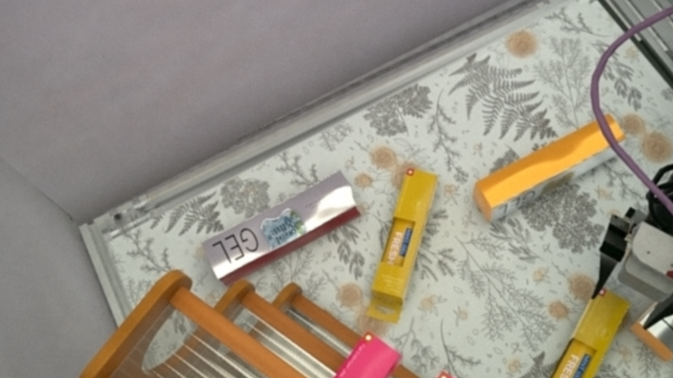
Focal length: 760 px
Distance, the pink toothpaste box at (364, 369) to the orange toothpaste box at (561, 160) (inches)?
14.3 inches
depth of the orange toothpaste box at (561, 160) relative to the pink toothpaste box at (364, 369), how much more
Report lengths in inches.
8.2 inches
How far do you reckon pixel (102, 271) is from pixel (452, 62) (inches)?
19.9 inches
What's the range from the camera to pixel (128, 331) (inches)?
21.9 inches
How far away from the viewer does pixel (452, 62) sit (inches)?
38.3 inches
